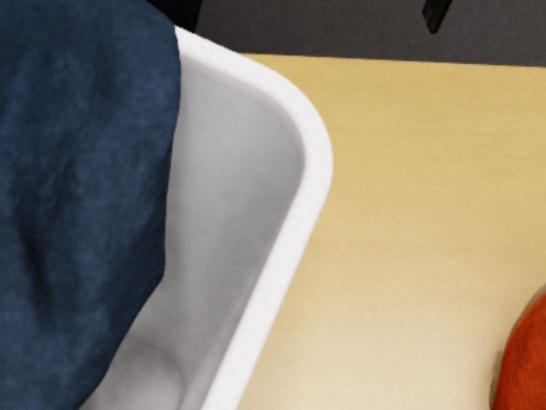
- Give the depth of the point at (142, 288) relative to the camera.
a. 11.7 inches b. 2.5 inches c. 7.0 inches d. 4.2 inches
- a
- I need to know which is nearer the camera, the point at (274, 310) or the point at (120, 355).
a. the point at (274, 310) b. the point at (120, 355)
- a
- How far does the point at (299, 352) lie from the point of view of this shot?
a. 58.7 inches b. 17.0 inches c. 108.9 inches d. 31.6 inches
- b
- Camera-wise, the point at (435, 54) or the point at (117, 193), which is closer?
a. the point at (117, 193) b. the point at (435, 54)
- a
- Estimate the distance from the camera to the point at (241, 241).
a. 13.2 inches b. 27.5 inches
- a
- Quick check: how far is the point at (241, 241) from the point at (117, 193)?
a. 12.4 inches b. 2.6 inches c. 27.3 inches d. 5.6 inches
- b
